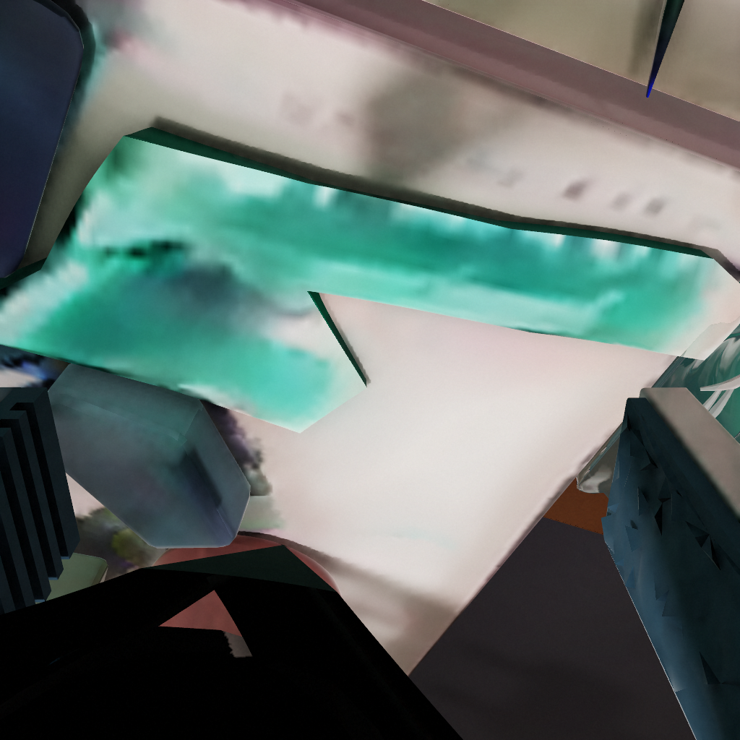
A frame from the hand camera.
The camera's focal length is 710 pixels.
shallower of the green fabric strip near (x=227, y=274) and the spot at pixel (x=686, y=704) - The spot at pixel (x=686, y=704).
camera range gap the spot at pixel (x=236, y=548) over the spot at pixel (x=534, y=282) - 81 mm.
closest to lens, the spot at pixel (x=273, y=542) or the spot at pixel (x=665, y=600) - The spot at pixel (x=665, y=600).
the green fabric strip near (x=227, y=274) → the spot at pixel (x=134, y=469) length - 72 mm.
dist the spot at pixel (x=236, y=548) to the spot at pixel (x=665, y=600) - 206 mm.
the spot at pixel (x=134, y=469) depth estimate - 217 mm.
